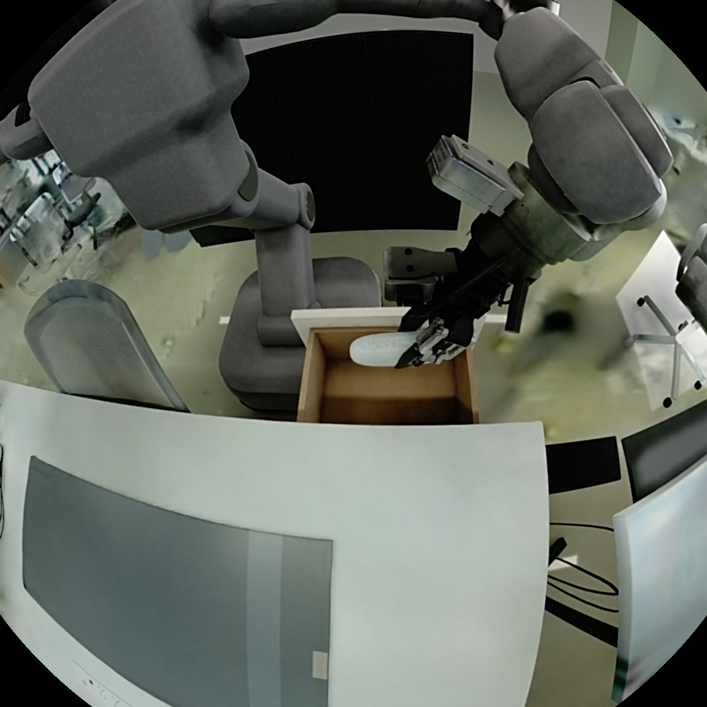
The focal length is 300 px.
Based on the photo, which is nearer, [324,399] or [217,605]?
[217,605]

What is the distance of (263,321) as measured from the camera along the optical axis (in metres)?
0.925

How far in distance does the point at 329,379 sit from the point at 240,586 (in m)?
0.392

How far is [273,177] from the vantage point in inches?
24.26

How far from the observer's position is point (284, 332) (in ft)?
3.022

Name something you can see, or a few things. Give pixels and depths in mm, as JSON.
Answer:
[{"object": "black rectangular panel", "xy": [575, 460], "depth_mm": 539}, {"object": "grey mat", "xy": [216, 591], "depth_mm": 264}]

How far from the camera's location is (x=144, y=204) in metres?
0.366

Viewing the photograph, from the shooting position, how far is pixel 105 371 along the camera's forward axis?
416mm

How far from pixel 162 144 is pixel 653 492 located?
2.267 ft

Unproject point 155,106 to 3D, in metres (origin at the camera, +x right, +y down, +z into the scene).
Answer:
(-0.233, -0.290, 0.215)

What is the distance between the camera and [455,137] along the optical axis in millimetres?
145

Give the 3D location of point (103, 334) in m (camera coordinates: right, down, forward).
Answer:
(-0.393, -0.031, 0.363)

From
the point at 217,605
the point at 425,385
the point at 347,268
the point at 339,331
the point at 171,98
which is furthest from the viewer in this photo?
the point at 347,268

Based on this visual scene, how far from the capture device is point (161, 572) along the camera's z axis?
27.6 cm

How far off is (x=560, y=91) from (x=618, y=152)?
5.5 cm

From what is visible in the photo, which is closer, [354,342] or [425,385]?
[354,342]

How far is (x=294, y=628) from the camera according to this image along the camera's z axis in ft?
0.784

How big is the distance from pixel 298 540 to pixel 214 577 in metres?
0.128
